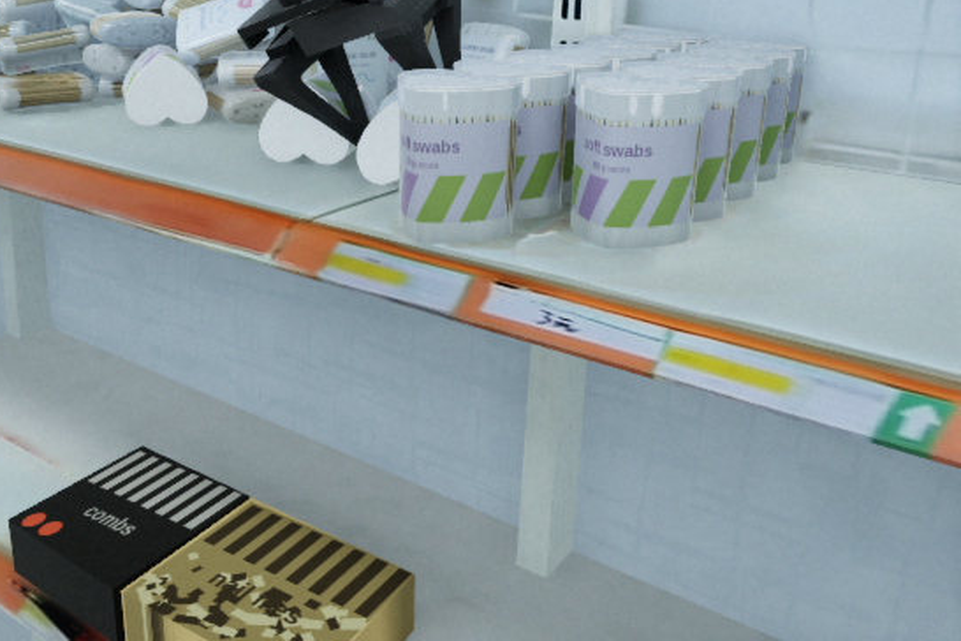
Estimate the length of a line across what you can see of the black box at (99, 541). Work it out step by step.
Actual span ≈ 14.8 cm
Opposite edges: (51, 597), (171, 459)
Apparent span = √((171 - 51)² + (597 - 459)²) = 183 px
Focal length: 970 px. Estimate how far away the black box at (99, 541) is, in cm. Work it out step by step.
Distance from the camera = focal length × actual span / apparent span = 970 × 14.8 / 183 = 78.4 cm
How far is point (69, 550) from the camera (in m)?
0.74
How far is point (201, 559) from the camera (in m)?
0.73
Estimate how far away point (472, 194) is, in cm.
46.0
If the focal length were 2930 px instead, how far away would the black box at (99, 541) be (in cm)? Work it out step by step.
Distance from the camera = focal length × actual span / apparent span = 2930 × 14.8 / 183 = 237.0 cm
